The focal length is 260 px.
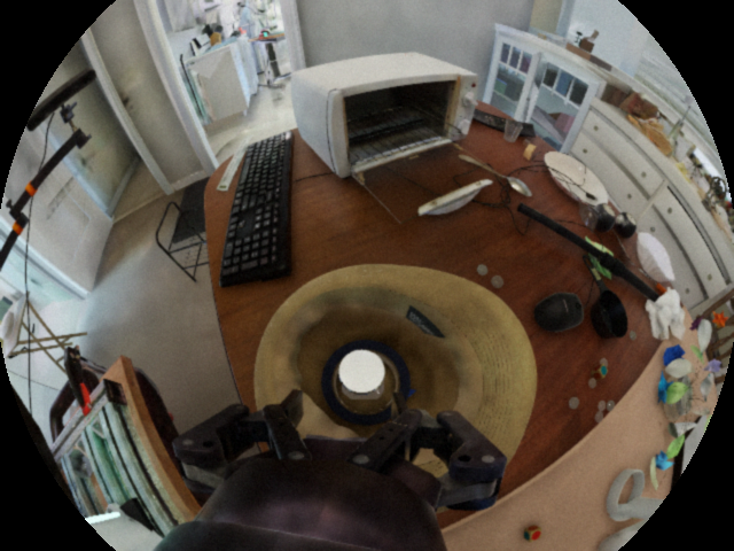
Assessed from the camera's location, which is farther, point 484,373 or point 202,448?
point 484,373

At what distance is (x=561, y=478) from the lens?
0.217 meters

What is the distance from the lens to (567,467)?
223 millimetres

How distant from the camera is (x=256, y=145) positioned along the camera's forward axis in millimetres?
592

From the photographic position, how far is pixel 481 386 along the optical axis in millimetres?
212

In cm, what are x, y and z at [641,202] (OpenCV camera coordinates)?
(166.3, -44.1, 86.1)

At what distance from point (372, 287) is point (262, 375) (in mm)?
156

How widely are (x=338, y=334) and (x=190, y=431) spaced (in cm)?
25.6

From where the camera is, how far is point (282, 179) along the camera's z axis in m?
0.493

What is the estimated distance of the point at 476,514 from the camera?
8.37 inches

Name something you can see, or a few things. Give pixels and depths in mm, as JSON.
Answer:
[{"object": "white toaster oven", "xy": [415, 95], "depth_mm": 543}, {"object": "blue tape roll", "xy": [404, 382], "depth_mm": 289}, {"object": "black keyboard", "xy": [258, 210], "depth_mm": 452}, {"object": "black measuring cup", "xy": [614, 323], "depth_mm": 320}, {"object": "black computer mouse", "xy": [554, 319], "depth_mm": 321}]

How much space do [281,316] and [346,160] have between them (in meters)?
0.321

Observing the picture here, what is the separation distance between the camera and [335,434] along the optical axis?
0.214 m

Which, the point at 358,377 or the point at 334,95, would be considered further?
the point at 334,95

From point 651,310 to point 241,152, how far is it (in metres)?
1.117

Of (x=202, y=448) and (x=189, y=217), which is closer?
(x=202, y=448)

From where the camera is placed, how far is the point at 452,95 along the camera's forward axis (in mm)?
445

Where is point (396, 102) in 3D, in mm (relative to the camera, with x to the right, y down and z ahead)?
(83, -492, 615)
